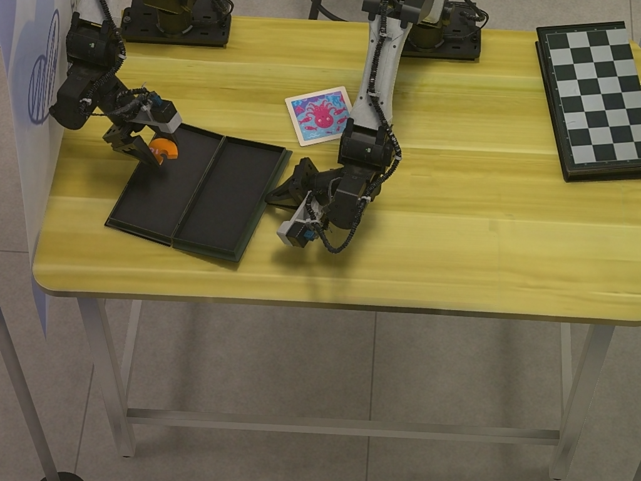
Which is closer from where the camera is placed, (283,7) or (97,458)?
(97,458)

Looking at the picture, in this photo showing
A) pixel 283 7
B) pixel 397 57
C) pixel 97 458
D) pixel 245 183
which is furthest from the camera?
pixel 283 7

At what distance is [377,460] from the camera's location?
308.9 cm

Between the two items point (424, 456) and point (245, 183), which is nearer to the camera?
point (245, 183)

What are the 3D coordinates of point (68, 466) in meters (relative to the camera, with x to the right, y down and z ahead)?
(-0.520, 0.467, 3.081)

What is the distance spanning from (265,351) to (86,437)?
0.423 metres

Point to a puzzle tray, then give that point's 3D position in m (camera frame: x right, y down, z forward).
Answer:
(293, 121), at (-0.047, -0.211, 2.639)

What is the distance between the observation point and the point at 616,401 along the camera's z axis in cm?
316.5

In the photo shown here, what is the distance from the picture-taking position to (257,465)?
10.114 feet

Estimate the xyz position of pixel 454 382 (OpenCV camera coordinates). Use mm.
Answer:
(287, 303, 3190)

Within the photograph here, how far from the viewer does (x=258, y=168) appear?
2.565 m

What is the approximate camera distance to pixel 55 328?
3.265 metres

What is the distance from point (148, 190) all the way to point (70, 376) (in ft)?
2.569

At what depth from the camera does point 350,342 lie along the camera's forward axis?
324.5cm

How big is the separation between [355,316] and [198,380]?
37.4cm

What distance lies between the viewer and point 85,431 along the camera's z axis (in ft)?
10.255

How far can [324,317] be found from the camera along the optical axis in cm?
328.0

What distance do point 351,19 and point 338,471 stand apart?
124.5cm
